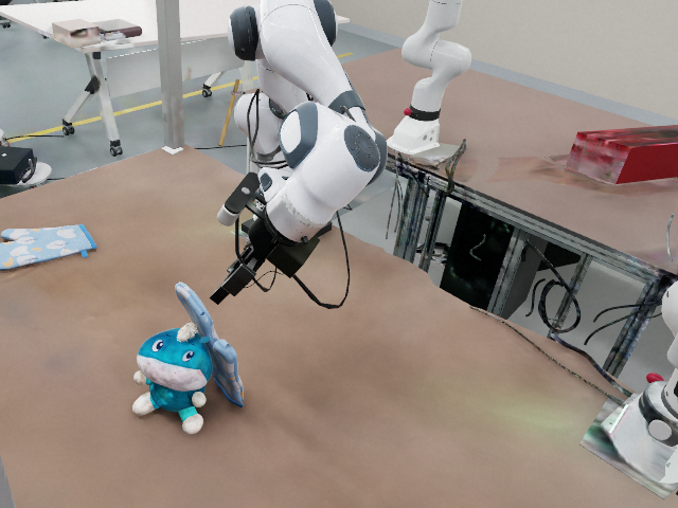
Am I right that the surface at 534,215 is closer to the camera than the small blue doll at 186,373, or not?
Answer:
No.
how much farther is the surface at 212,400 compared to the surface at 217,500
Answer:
17.2 cm.
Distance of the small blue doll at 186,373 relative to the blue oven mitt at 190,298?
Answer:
13.0 cm.
